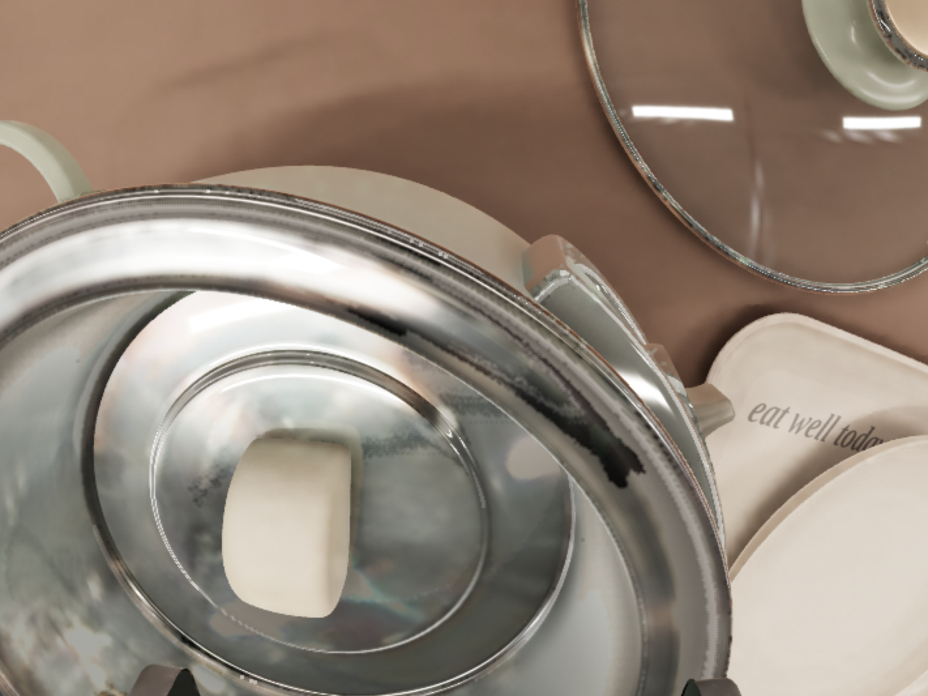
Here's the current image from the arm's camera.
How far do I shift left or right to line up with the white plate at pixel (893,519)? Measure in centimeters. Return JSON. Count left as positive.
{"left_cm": -23.2}
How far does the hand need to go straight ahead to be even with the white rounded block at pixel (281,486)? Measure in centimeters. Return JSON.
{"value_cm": 9.0}
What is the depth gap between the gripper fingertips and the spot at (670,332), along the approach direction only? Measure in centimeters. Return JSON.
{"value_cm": 16.4}
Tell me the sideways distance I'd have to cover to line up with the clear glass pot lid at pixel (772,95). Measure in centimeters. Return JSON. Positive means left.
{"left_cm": -11.4}
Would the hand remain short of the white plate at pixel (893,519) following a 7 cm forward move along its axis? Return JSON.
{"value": true}
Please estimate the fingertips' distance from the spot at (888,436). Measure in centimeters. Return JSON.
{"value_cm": 26.9}
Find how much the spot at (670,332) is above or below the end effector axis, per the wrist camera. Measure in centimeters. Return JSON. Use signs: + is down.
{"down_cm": -1.3}
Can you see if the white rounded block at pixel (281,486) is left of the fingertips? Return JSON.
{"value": true}
